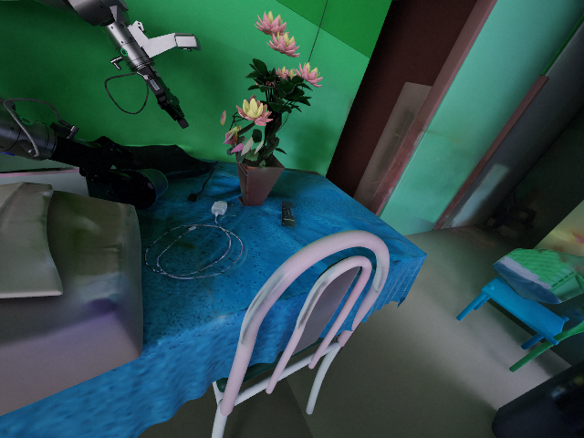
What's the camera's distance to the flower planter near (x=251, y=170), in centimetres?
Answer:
Roughly 62.7cm.
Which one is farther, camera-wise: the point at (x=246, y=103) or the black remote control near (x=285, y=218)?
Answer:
The black remote control near (x=285, y=218).
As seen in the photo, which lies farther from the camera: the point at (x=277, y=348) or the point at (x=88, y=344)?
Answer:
The point at (x=277, y=348).
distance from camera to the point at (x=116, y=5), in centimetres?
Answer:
Roughly 46.9cm.
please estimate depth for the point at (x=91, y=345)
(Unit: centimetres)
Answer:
Roughly 26.1cm.
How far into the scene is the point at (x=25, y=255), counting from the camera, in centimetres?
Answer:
Roughly 27.5cm.
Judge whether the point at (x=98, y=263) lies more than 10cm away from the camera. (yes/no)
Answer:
Yes.
